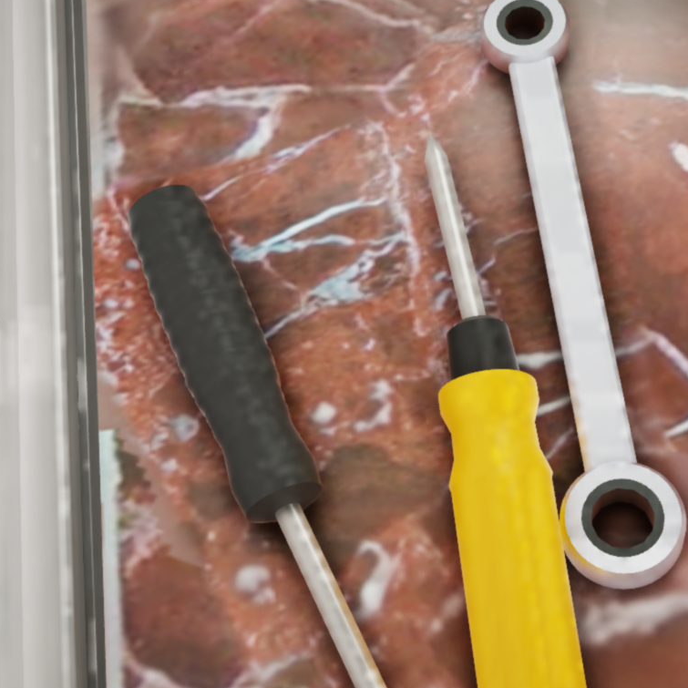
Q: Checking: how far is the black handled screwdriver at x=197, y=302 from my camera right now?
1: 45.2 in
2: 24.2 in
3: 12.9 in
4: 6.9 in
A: 3
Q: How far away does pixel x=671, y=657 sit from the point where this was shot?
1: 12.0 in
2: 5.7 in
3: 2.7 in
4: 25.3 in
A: 1
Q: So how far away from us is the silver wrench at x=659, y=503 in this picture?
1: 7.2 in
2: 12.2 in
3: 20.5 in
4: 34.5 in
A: 2
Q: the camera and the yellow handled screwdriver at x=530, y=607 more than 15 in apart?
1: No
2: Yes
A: 1
